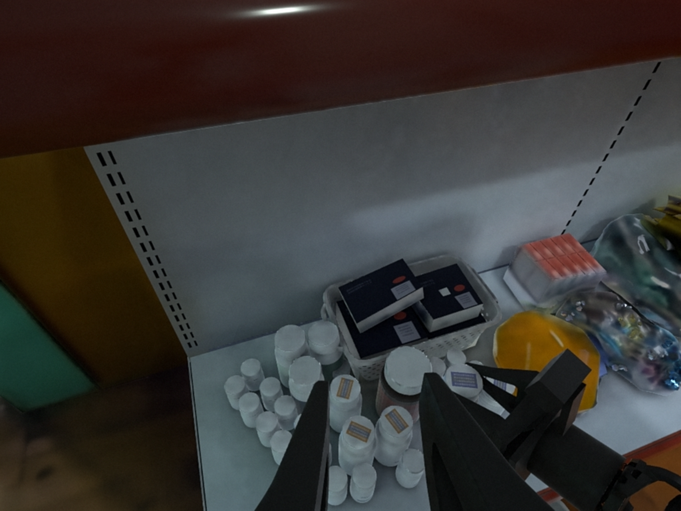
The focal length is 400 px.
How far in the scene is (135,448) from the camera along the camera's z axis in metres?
0.706

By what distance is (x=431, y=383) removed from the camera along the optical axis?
0.090 meters

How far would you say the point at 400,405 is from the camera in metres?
0.508

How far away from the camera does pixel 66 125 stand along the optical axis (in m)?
0.079

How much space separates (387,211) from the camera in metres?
0.563

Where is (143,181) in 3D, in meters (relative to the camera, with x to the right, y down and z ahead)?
(-0.201, -0.076, 0.409)

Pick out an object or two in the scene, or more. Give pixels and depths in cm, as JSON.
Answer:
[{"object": "small white bottle", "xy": [366, 472], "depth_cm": 46.8}, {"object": "box", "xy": [381, 285], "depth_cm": 58.6}, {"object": "yellow-brown snack bag", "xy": [665, 237], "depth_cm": 71.3}]

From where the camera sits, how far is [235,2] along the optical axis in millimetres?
78

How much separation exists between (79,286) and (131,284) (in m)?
0.068

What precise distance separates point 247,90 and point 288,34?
1.4cm

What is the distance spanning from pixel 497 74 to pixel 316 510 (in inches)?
4.16

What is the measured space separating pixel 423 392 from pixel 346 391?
1.409 ft

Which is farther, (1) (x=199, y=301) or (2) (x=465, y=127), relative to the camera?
(1) (x=199, y=301)

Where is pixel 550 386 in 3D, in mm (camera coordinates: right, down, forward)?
(155, 97, 297)

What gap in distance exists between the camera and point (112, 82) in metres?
0.077

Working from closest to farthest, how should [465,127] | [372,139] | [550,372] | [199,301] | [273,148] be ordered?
1. [550,372]
2. [273,148]
3. [372,139]
4. [465,127]
5. [199,301]

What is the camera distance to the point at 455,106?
477mm

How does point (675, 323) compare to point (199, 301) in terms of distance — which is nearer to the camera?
point (199, 301)
